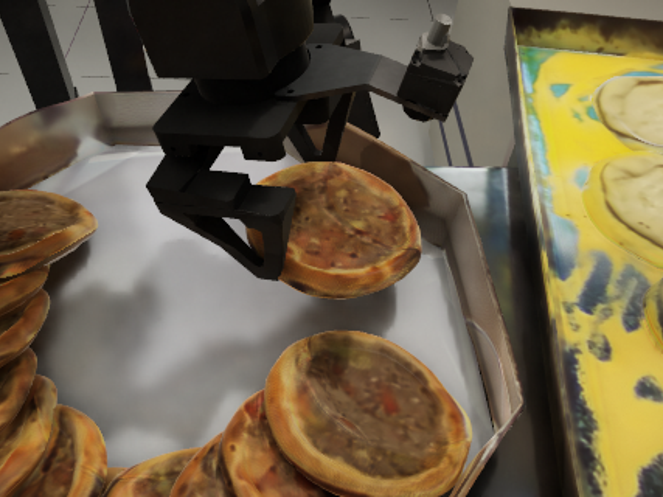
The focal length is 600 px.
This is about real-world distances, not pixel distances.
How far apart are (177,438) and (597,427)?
231 millimetres

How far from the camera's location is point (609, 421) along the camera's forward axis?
33.7cm

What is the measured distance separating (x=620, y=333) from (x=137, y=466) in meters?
0.292

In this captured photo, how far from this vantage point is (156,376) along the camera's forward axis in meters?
0.340

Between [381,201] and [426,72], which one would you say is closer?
[426,72]

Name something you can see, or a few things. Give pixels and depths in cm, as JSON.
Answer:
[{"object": "baked pastry", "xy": [340, 430], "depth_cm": 29.3}, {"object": "round meat pastry", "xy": [371, 229], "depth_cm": 35.8}]

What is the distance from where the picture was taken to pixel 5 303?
32.1 cm

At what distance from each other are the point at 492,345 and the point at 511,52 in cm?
30.8

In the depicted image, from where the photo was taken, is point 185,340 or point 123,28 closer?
point 185,340

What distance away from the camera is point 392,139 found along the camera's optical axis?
7.118ft

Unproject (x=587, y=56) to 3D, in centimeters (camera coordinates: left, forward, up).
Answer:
(-24.4, 56.7, 18.2)

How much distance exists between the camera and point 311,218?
355 millimetres

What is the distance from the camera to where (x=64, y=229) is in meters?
0.357

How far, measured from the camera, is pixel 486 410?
0.338 m

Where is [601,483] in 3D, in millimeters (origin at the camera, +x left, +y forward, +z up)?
(-143, 315, -124)

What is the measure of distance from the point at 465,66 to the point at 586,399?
20.8 centimetres

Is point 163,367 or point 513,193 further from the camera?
point 513,193

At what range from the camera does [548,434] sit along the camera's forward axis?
335 mm
